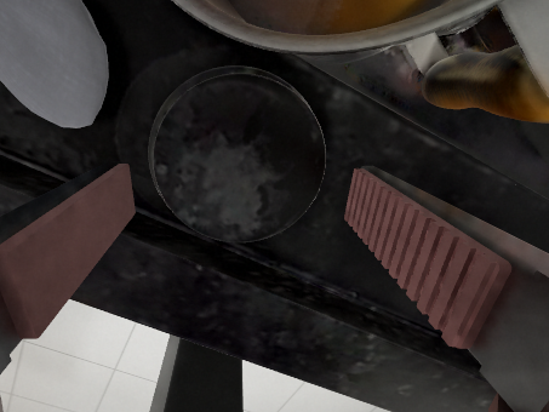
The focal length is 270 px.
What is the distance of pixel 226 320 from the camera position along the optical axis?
13.7 cm

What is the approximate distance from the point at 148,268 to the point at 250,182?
6.2cm

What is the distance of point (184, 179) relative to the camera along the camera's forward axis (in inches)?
4.22

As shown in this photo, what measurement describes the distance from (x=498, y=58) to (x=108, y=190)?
13.3cm

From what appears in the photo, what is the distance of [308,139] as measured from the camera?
0.108m

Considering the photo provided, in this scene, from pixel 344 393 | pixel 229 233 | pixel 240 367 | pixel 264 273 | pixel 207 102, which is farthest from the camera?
pixel 240 367

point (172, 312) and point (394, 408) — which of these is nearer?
point (172, 312)

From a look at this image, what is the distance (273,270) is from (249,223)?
0.147 feet

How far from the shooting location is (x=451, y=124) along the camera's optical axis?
0.952 ft

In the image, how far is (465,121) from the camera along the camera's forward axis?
29.3 cm

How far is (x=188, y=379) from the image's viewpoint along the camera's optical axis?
451mm

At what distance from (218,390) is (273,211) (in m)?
0.486

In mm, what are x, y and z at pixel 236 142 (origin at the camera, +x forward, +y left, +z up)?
(105, 16, 24)

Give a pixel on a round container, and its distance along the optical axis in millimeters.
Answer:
(207, 176), 108 millimeters

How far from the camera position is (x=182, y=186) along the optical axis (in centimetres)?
10.8

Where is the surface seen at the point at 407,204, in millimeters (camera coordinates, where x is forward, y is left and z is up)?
(73, -31, 0)

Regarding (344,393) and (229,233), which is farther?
(344,393)

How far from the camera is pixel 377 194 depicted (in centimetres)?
8.5
